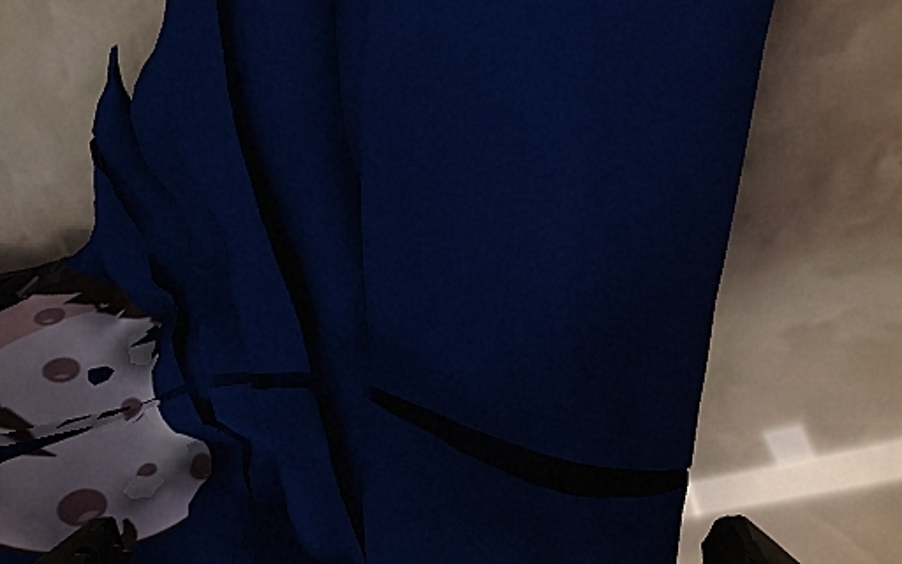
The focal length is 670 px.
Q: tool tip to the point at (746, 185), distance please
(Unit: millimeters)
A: 83mm
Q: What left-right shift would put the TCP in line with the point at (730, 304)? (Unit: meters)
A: 0.059m right
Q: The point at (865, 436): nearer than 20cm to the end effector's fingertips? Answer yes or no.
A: Yes
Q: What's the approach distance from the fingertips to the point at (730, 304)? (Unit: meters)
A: 0.041m
